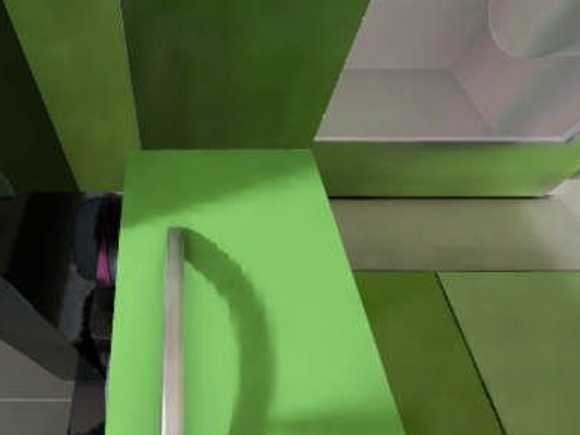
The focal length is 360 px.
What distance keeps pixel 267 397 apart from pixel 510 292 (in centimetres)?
51.4

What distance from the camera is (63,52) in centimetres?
32.3

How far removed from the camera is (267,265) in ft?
0.85

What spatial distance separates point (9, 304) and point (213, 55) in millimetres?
319

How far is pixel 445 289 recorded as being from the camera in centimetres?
60.0

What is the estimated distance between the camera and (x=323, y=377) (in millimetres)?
228

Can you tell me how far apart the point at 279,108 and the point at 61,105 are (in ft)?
0.89

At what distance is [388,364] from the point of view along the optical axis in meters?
0.51

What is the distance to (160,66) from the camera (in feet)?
1.20

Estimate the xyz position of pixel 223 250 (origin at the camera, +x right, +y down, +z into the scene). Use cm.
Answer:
(-5.5, 2.3, 25.5)

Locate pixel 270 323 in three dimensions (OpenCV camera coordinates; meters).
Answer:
(-0.019, 0.068, 0.236)

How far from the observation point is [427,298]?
58.3 centimetres

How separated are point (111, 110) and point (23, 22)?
0.13 meters

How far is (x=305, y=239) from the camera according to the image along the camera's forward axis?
0.28 meters

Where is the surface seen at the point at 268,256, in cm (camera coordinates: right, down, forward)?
(-2.3, 2.8, 26.4)

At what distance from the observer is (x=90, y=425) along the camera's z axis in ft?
2.30
